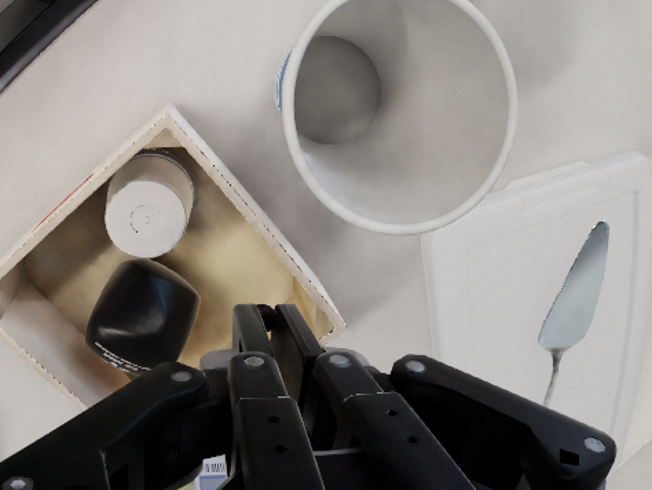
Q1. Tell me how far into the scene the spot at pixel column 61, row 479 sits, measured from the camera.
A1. 7.3 cm

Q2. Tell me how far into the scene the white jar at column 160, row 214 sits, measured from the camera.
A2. 23.1 cm

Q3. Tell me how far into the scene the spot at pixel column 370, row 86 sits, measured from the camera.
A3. 28.2 cm

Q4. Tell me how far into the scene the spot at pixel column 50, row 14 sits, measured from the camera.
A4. 93.2 cm

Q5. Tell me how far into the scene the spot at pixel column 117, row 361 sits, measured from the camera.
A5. 24.3 cm

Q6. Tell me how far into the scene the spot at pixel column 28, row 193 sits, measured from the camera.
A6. 25.9 cm

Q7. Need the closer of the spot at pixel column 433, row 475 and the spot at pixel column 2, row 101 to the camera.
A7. the spot at pixel column 433, row 475

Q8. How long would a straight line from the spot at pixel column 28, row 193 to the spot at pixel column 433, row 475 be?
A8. 26.0 cm

